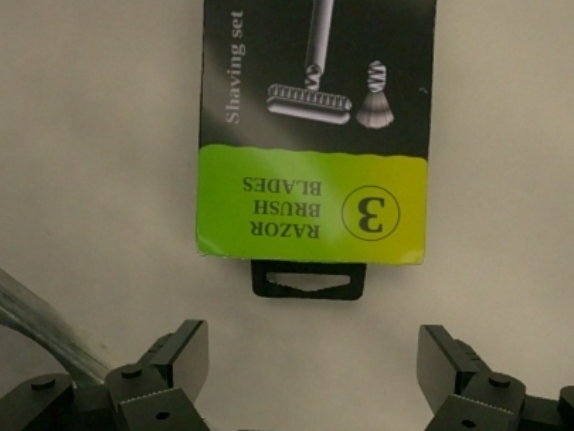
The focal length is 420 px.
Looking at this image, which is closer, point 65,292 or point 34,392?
point 34,392

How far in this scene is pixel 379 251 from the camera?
17.6cm

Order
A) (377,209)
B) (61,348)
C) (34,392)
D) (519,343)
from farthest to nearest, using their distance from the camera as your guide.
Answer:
(61,348)
(519,343)
(377,209)
(34,392)

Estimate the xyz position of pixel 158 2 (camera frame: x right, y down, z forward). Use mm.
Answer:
(-69, -115, 242)

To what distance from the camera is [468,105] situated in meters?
0.233

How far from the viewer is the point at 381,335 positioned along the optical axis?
22.8 cm

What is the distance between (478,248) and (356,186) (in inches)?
3.83

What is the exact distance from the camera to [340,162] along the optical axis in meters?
0.179

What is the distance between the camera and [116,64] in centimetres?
24.1

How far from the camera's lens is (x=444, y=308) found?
228 mm

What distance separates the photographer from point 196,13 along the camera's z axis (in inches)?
9.49

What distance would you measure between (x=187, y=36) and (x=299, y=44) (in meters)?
0.088

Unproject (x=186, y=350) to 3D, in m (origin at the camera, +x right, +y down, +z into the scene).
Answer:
(-0.029, 0.040, 0.122)

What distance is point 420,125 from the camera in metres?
0.179

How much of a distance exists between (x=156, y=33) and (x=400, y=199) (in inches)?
6.44

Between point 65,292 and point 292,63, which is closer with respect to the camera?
point 292,63

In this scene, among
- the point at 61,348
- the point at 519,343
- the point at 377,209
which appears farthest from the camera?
the point at 61,348

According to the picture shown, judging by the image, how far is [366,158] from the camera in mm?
179

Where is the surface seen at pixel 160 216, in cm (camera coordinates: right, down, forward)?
(-6.9, 0.1, 23.7)

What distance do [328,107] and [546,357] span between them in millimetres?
184

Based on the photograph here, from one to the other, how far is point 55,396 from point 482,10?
0.262 metres

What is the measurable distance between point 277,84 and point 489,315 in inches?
6.60
